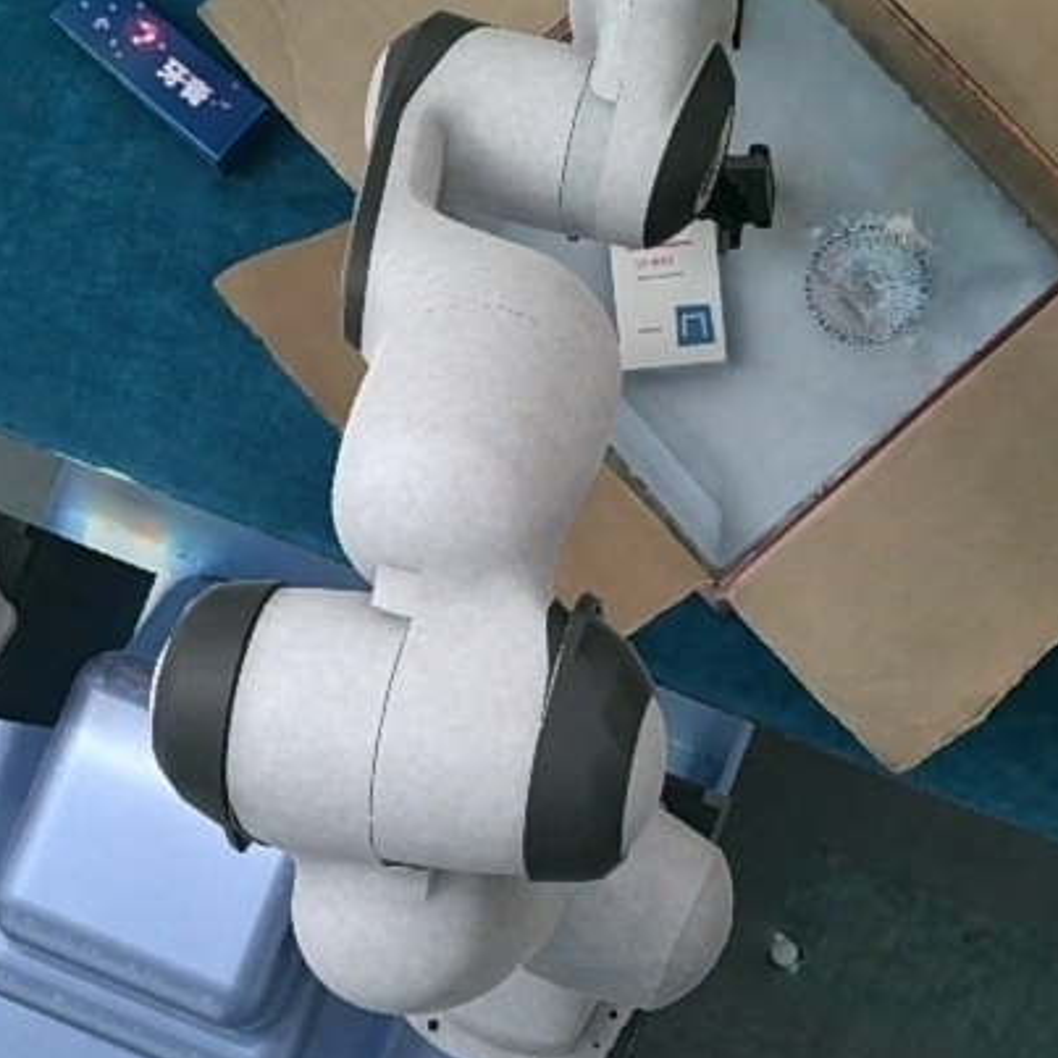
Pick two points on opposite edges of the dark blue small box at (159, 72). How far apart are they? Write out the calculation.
Actual size ≈ 5.2 cm
Opposite edges: (139, 97), (188, 39)
Size in pixels = sqrt((188 - 139)^2 + (97 - 39)^2) = 76 px
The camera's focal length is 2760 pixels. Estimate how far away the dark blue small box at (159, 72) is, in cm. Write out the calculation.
Depth = focal length * actual size / size in pixels = 2760 * 5.2 / 76 = 188.8 cm
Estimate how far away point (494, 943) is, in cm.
121.0
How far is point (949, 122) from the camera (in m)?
1.792
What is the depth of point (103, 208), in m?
1.919
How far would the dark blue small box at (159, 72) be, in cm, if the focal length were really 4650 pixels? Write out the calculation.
Depth = focal length * actual size / size in pixels = 4650 * 5.2 / 76 = 318.2 cm
